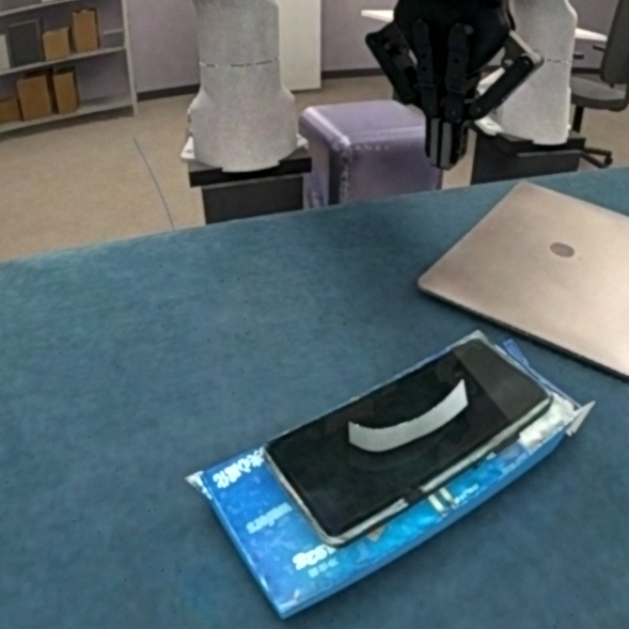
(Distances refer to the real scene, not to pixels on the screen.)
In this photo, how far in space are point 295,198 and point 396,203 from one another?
0.521ft

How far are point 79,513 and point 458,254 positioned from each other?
1.313 feet

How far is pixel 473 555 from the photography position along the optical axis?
26.5 cm

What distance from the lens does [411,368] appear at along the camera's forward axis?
32.5 cm

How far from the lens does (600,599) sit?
0.755 feet

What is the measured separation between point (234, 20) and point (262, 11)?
0.124 feet

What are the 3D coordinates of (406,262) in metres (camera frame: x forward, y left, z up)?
(0.507, -0.092, 0.052)

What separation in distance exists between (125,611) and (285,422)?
0.549 feet

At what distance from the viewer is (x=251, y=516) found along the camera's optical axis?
0.246 metres

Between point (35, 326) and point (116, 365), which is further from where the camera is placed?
point (35, 326)

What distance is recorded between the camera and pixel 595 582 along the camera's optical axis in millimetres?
239

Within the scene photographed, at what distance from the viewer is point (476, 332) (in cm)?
35.0

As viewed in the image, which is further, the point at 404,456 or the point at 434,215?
the point at 434,215

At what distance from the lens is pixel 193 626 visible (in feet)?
0.777

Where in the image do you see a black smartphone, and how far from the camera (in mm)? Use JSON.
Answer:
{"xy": [373, 488], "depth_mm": 249}

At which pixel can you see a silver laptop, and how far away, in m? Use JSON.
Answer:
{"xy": [595, 271], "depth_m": 0.462}

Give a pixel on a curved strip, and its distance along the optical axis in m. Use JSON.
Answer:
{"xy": [362, 437], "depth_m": 0.262}

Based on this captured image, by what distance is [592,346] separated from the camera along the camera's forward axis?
14.96 inches

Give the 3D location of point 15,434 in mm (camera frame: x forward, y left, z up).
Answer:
(333, 223, -95)

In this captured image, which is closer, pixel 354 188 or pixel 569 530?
pixel 569 530
